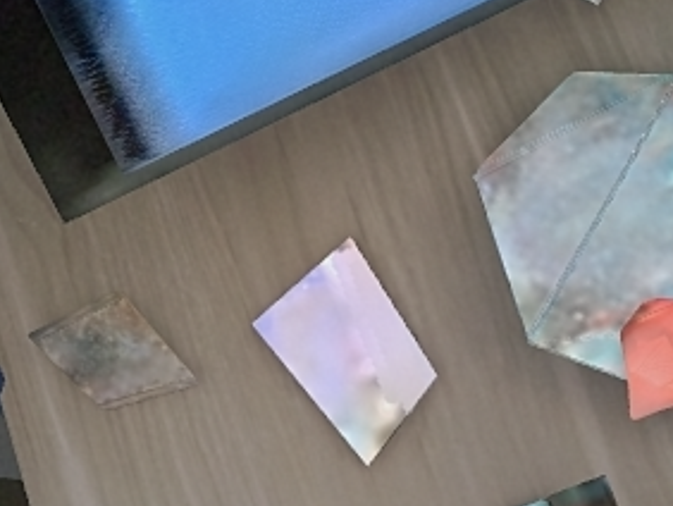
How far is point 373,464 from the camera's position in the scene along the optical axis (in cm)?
100.8

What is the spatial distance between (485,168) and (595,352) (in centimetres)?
12.2

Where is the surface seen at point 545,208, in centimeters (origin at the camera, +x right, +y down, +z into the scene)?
(11.7, -2.5, 99.6)

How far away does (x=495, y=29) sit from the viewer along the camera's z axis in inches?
42.41

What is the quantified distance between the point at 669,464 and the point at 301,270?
0.788 ft

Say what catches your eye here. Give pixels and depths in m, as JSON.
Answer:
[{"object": "grey plastic package", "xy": [564, 218], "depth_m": 0.994}]

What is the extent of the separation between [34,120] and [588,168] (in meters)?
0.338

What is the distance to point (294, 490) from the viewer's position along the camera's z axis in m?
1.009

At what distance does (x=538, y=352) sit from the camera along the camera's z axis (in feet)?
3.338

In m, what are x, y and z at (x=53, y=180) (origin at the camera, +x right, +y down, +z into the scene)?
(-0.136, -0.035, 0.856)

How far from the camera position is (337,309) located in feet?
3.380

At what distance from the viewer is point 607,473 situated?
3.258 feet

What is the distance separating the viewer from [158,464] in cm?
102.1

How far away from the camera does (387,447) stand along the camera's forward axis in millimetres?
1010

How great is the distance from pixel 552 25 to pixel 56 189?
355 millimetres
